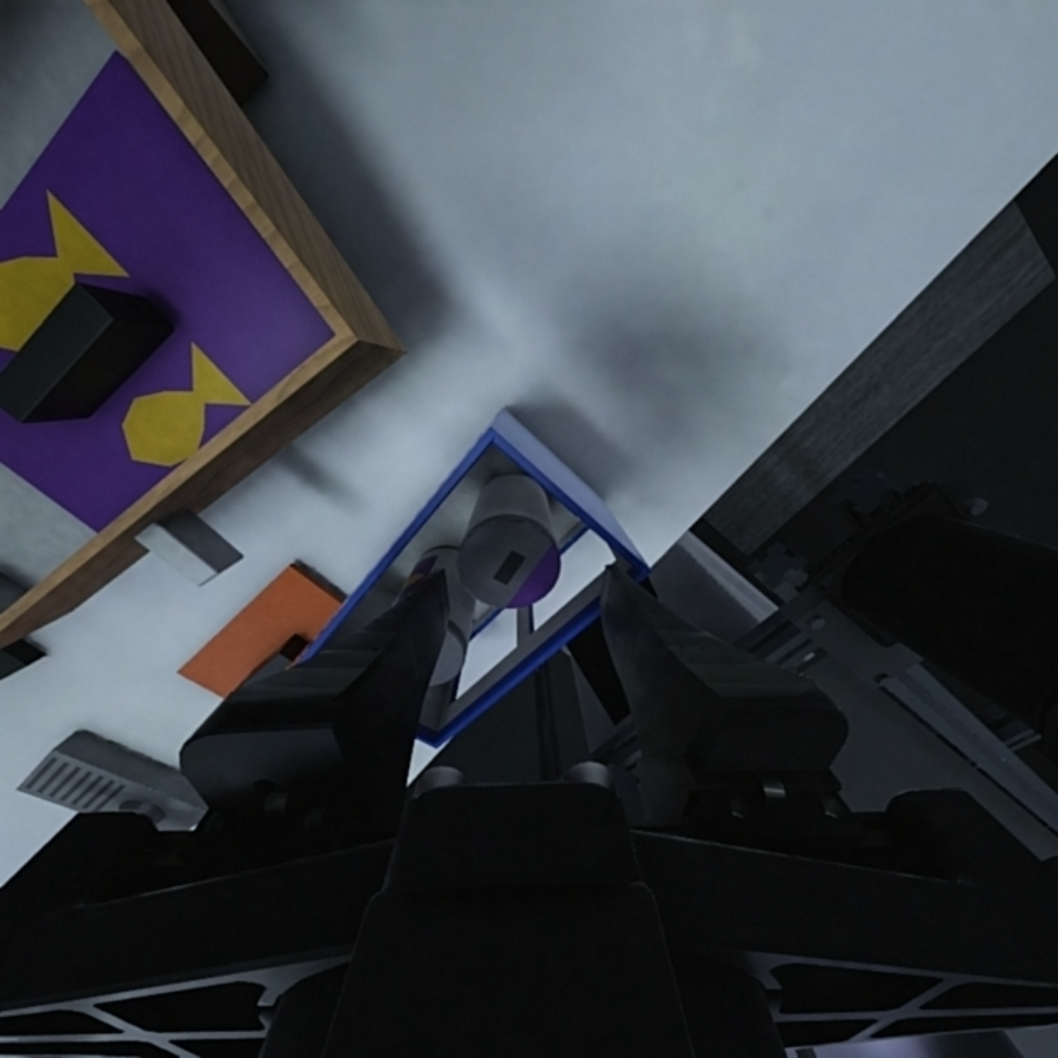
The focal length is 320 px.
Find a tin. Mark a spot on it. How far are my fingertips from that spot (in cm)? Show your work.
Where the fingertips would meet: pixel (524, 590), depth ≈ 12.1 cm
Tin: pixel (502, 554), depth ≈ 13.2 cm
Forward = object depth - fingertip depth = 13.2 - 12.1 = 1.1 cm
Right of the fingertips ≈ -0.9 cm
Down from the fingertips ≈ -1.2 cm
Straight-line distance = sqrt(forward^2 + right^2 + down^2) = sqrt(1.1^2 + (-0.9)^2 + (-1.2)^2) = 1.9 cm
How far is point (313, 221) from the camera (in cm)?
10.8
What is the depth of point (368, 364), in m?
0.11
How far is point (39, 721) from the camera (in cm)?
27.8
